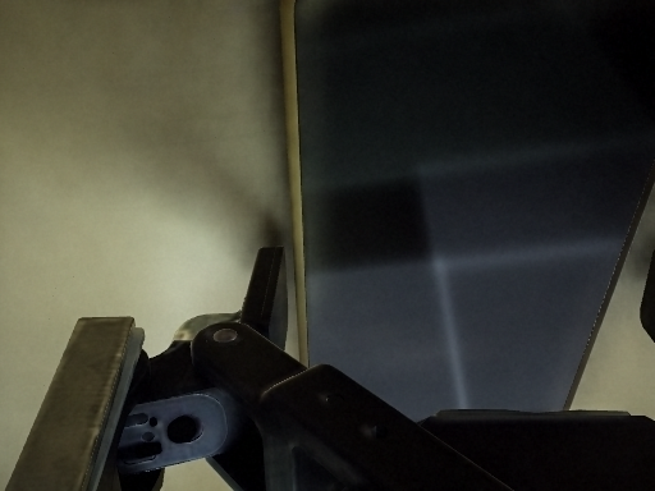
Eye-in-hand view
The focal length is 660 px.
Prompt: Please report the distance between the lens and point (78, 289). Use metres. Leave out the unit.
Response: 0.172

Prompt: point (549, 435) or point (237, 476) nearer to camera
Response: point (549, 435)

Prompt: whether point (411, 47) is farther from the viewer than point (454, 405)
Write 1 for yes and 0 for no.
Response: 0

